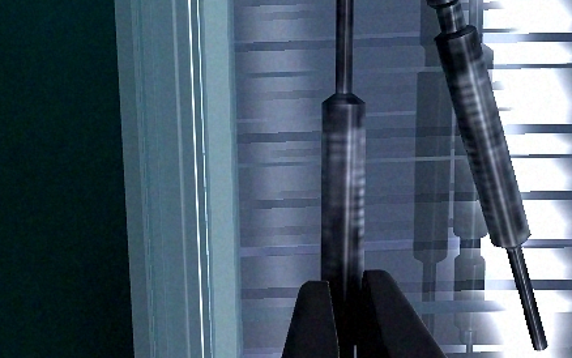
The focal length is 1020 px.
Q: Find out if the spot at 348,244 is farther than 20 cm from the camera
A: no
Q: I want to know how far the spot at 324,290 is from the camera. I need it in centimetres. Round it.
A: 13 cm
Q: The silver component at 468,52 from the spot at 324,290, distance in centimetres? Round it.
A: 4 cm
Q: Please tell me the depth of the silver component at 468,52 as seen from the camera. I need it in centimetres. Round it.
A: 14 cm
